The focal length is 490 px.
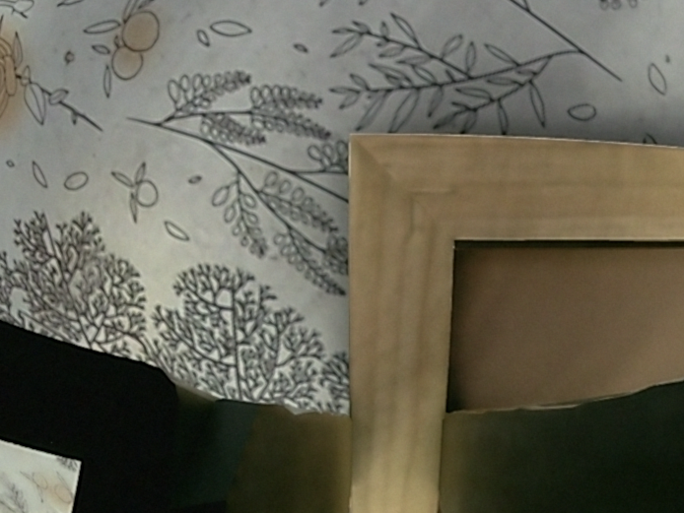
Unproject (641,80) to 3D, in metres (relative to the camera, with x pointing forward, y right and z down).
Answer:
(0.085, 0.064, -0.037)

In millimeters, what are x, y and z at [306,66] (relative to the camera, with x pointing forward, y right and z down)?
(93, -8, -38)

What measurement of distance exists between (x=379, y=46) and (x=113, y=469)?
0.091m

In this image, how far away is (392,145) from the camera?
67 millimetres

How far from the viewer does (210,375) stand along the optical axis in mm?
106

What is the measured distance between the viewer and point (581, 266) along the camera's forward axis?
7.4 centimetres

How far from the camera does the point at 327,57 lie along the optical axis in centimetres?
9.2

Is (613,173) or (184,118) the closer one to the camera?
(613,173)

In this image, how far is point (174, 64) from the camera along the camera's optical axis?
0.313 ft

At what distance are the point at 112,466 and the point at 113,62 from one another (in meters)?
0.105

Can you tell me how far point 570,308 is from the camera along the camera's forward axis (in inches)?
2.95

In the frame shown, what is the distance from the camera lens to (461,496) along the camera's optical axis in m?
0.059

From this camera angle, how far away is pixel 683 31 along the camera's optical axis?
0.268 ft

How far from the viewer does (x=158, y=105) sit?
0.097 metres

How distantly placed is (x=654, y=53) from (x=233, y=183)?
9.6 cm

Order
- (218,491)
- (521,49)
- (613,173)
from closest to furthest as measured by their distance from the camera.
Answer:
(218,491), (613,173), (521,49)

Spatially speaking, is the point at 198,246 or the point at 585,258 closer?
the point at 585,258

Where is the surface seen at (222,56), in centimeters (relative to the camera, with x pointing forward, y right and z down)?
(9.4, -2.6, -4.1)

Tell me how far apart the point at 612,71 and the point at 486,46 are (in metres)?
0.028

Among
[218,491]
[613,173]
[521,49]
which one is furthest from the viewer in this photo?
[521,49]

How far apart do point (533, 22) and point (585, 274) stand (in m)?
0.053

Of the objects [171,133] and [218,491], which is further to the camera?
[171,133]

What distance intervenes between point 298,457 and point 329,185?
0.073 meters
